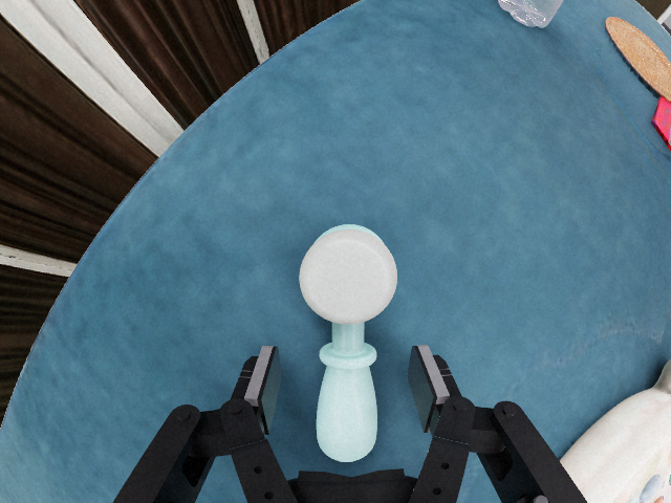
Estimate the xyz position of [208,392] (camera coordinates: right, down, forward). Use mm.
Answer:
(-79, 88, 168)

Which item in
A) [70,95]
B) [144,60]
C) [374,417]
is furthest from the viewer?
[144,60]

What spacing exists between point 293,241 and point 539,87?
0.776ft

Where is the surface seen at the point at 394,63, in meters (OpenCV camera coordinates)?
(0.045, -0.142, 0.201)

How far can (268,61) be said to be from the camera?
20.6 cm

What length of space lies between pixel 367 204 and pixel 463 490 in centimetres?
20.0

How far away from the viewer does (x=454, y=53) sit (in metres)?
0.202

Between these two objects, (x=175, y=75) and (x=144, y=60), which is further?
(x=175, y=75)

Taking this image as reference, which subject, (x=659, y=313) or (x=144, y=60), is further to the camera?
(x=144, y=60)

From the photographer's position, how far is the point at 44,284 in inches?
21.89

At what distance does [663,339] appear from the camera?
0.506 feet

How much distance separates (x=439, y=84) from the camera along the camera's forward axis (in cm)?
19.6

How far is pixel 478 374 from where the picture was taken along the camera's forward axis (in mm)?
163

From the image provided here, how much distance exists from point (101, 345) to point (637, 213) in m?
0.443

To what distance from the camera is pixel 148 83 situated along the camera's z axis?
377 millimetres

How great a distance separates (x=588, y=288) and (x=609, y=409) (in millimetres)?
102

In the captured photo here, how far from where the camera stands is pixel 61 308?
0.180 metres
